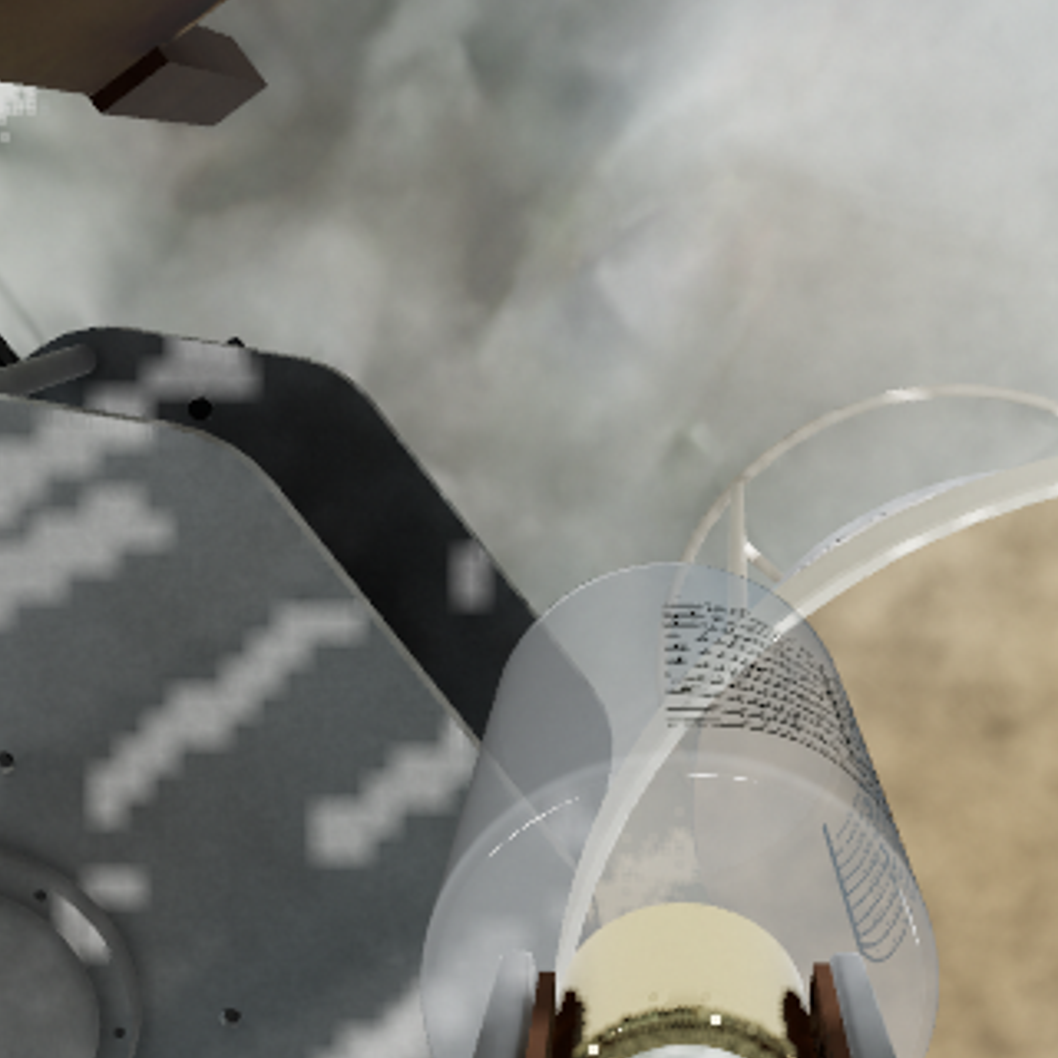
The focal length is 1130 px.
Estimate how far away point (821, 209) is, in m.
0.904
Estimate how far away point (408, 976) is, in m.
0.614
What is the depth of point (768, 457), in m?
0.931
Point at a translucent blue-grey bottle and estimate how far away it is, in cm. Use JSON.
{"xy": [659, 748], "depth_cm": 13.9}
